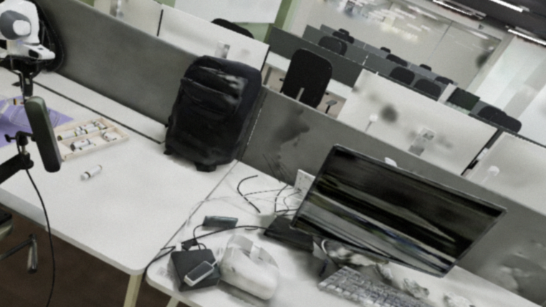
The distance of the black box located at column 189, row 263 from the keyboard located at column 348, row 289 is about 55 centimeters.
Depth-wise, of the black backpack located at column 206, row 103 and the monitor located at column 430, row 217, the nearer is the monitor.
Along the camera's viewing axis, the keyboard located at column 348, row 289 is 102 centimeters out.
